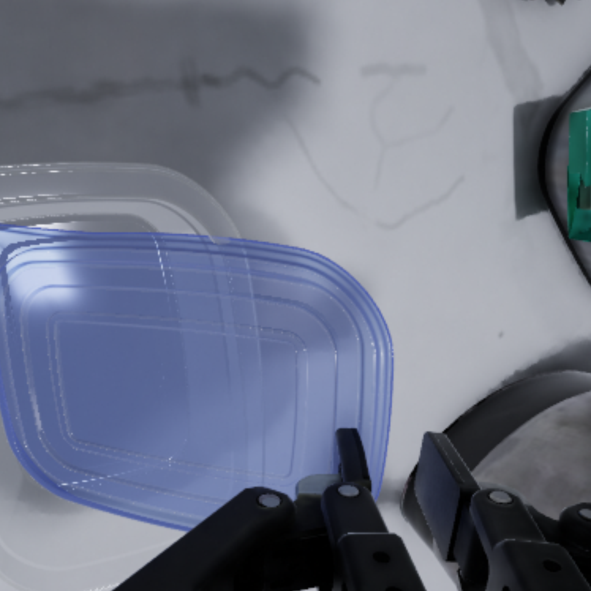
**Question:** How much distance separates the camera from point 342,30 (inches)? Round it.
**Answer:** Around 10 in.

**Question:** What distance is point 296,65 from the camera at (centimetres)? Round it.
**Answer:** Around 26 cm.

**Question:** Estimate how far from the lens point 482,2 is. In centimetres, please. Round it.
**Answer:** Around 29 cm.

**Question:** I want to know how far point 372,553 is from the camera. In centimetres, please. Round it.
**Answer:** Around 9 cm.

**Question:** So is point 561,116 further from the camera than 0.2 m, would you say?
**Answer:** Yes.

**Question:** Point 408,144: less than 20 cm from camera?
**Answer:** No.

